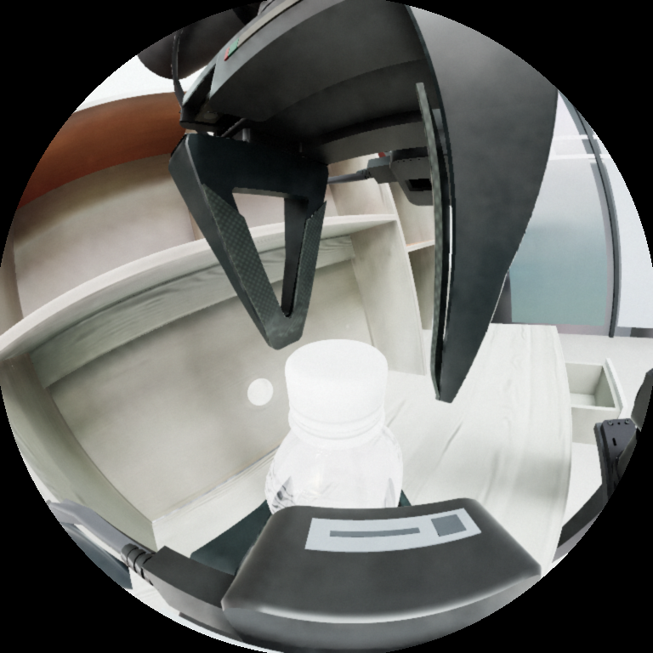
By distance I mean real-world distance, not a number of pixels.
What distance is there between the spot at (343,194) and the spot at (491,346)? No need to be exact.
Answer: ~51 centimetres
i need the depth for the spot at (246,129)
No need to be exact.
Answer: ~5 centimetres
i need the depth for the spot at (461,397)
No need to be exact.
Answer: ~36 centimetres
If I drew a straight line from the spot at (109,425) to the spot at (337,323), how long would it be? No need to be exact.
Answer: ~45 centimetres
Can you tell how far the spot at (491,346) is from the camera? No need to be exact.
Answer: ~47 centimetres
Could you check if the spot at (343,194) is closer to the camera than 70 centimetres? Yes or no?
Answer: yes
